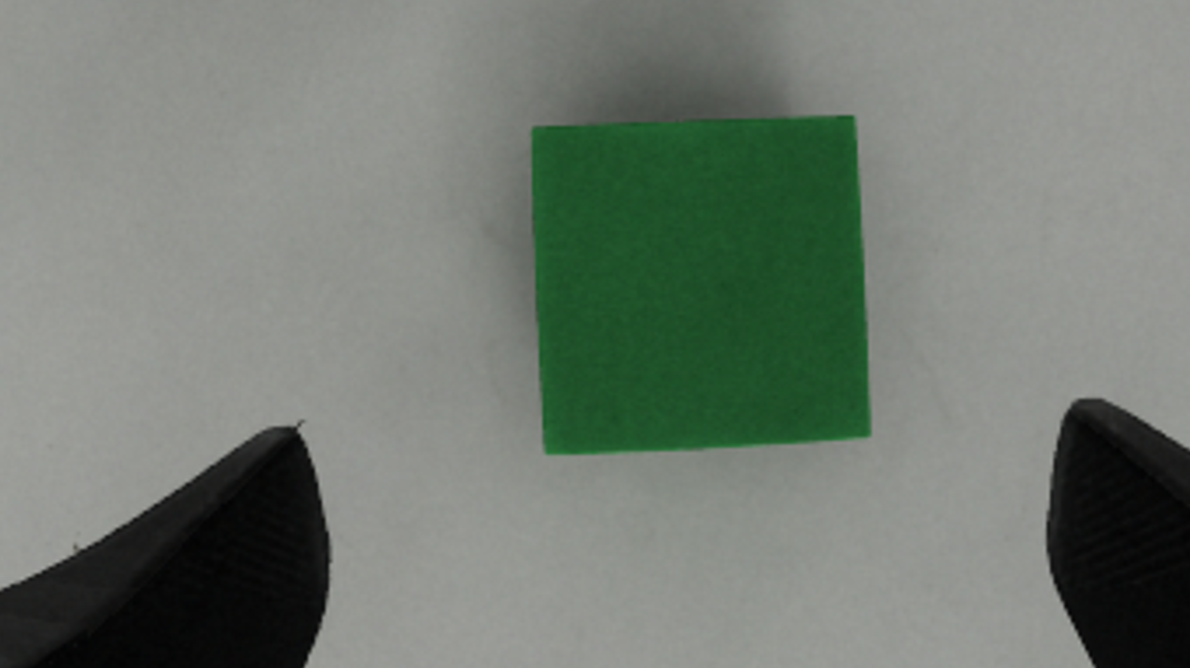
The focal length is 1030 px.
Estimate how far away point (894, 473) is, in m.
0.203
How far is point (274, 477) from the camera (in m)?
0.103
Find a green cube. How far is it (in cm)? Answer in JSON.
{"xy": [677, 351], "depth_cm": 15.3}
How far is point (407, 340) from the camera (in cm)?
19.9
